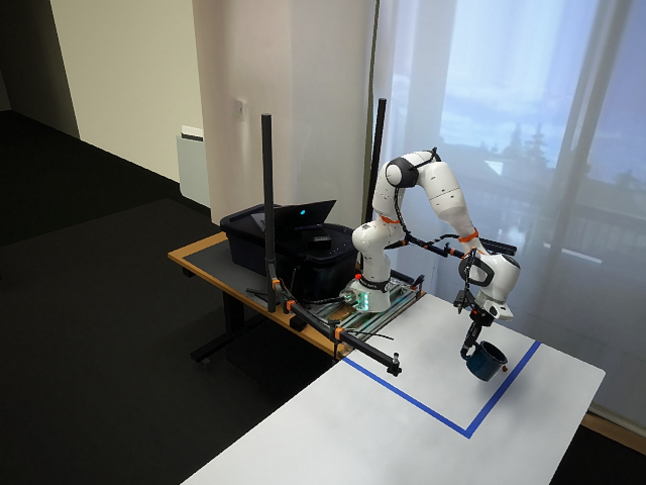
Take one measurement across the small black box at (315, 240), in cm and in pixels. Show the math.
True size ≈ 14.1 cm
Endpoints: (302, 240), (332, 240)
Size in the image = 332 − 302 = 30 px
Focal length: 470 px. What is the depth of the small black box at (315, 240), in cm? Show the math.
Depth = focal length × true size ÷ size in the image = 470 × 14.1 ÷ 30 = 220.9 cm
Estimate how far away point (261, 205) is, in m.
2.480
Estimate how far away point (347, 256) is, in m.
2.054
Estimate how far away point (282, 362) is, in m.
2.469
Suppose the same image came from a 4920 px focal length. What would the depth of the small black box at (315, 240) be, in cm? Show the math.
Depth = focal length × true size ÷ size in the image = 4920 × 14.1 ÷ 30 = 2312.4 cm
